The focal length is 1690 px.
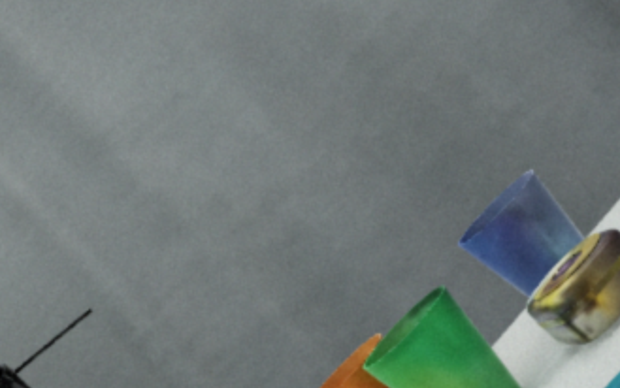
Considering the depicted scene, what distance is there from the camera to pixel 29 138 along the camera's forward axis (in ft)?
4.97

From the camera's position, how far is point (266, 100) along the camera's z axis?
1.58 m

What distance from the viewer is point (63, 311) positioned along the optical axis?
1495 mm

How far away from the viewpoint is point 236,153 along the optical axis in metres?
1.56

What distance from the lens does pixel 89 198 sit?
1517mm

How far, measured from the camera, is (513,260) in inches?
45.05

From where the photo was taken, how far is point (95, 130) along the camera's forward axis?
1.53 m

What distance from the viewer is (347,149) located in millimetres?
1590
